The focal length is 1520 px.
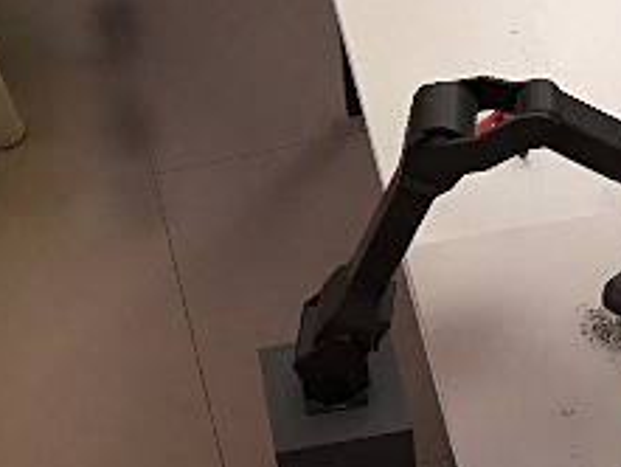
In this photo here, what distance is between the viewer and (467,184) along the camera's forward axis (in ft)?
5.769

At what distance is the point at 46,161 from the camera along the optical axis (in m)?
2.961

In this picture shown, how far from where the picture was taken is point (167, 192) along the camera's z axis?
9.422 feet

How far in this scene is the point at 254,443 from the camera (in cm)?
243.3

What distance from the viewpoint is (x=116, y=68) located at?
314.8 cm

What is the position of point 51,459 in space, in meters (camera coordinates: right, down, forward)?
(-0.411, 0.362, 2.445)

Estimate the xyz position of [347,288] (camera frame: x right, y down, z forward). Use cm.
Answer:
(3.4, 5.1, 141.5)

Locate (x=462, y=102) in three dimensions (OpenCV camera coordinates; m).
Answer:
(0.128, -0.110, 1.276)

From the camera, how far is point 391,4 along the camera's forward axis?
2015 millimetres

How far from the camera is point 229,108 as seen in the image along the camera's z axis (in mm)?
3032

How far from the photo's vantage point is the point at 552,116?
1.235 m

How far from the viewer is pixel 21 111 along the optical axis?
10.091ft
